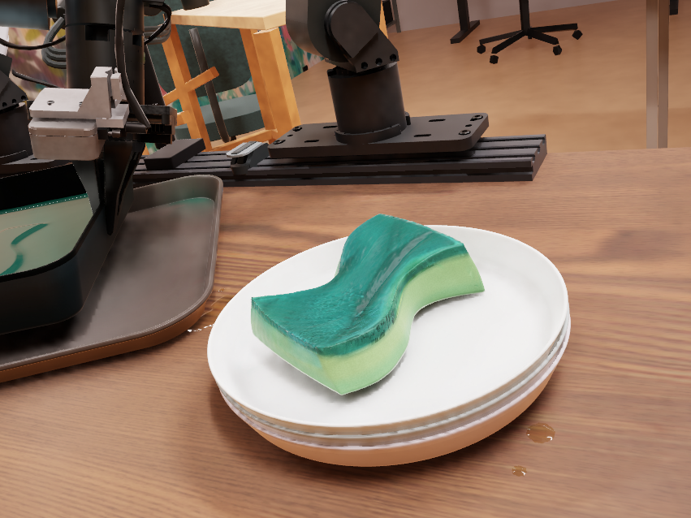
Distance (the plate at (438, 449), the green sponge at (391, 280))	9 cm
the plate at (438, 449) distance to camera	29 cm
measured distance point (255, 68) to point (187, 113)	41 cm
